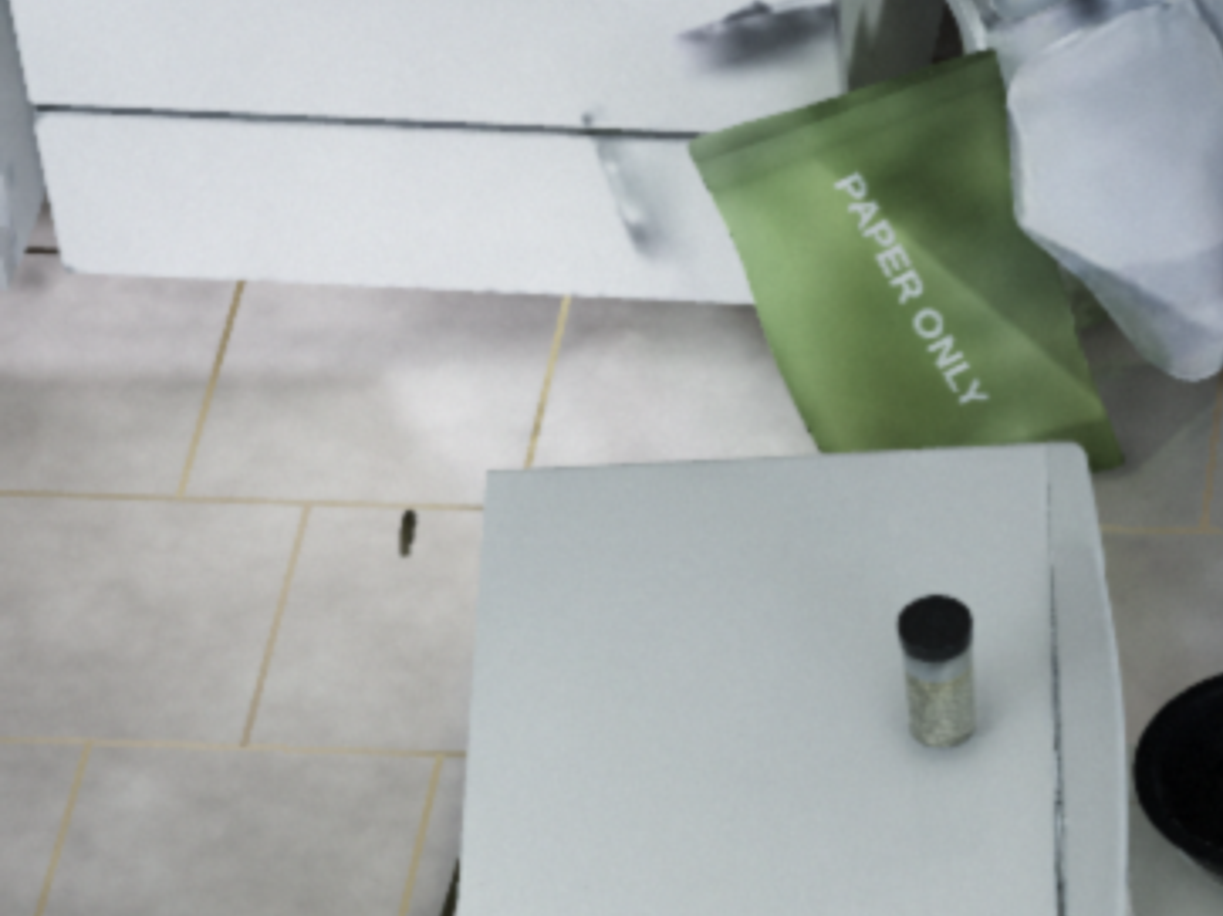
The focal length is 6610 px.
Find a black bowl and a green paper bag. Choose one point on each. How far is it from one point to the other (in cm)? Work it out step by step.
Black bowl: pixel (1197, 745), depth ≈ 433.1 cm
Green paper bag: pixel (869, 174), depth ≈ 560.0 cm
Difference across the image ≈ 46.9 cm
Depth difference = 560.0 - 433.1 = 126.9 cm
Straight-line distance = √(difference across the image² + depth difference²) = √(46.9² + 126.9²) = 135.3 cm
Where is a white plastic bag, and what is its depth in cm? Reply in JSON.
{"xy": [1167, 245], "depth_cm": 573.4}
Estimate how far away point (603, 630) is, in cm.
402.2
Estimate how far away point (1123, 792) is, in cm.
391.3
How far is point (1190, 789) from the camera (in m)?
4.327
